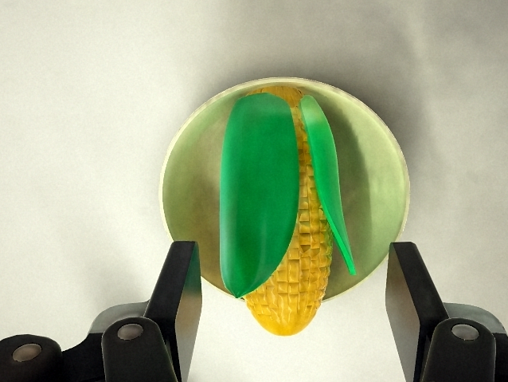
Input: How wide does the hand have to open to take the toy corn @ (282, 210)? Use cm.
Output: Around 4.0 cm.
Input: Before I go further, how long is the toy corn @ (282, 210)? Use cm.
Output: Around 8.0 cm.
Input: Give me the range from the camera to the toy corn @ (282, 210). Use cm.
Output: Around 17.1 cm.
